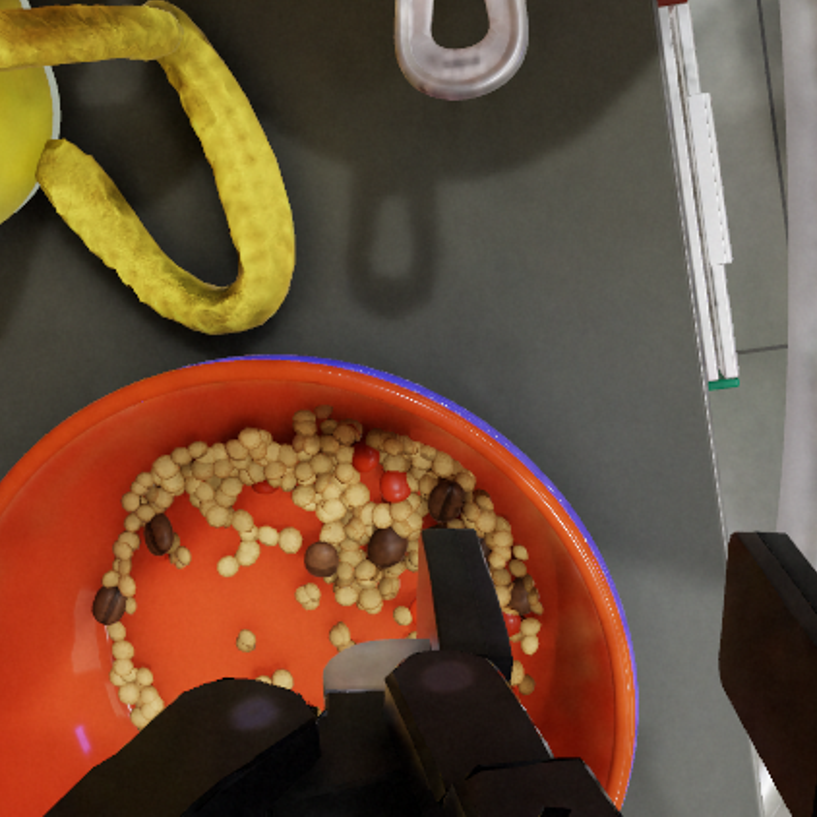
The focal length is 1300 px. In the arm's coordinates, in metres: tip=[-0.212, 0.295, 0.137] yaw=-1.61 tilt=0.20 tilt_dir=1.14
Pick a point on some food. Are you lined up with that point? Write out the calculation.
Food: at (337, 554)
Going straight down, the gripper lands at: (598, 408)
Gap right in the image ≈ -0.056 m
Gap up in the image ≈ -0.032 m
Image right, in the arm's axes = (cos(yaw), sin(yaw)) = (cos(-1.61), sin(-1.61)) = (-0.039, -0.999)
Image up, in the arm's axes = (-sin(yaw), cos(yaw)) = (0.999, -0.039)
Move = gap right × image right + gap up × image up = -0.056 × (-0.039, -0.999) + (-0.032) × (0.999, -0.039) = (-0.030, 0.057) m
New position = tip + move = (-0.212, 0.295) + (-0.030, 0.057) = (-0.242, 0.352) m
Distance to move = √((-0.030)² + 0.057²) = 0.064 m
Lined up (within 0.02 m)? 0.064 ≥ 0.02, so no
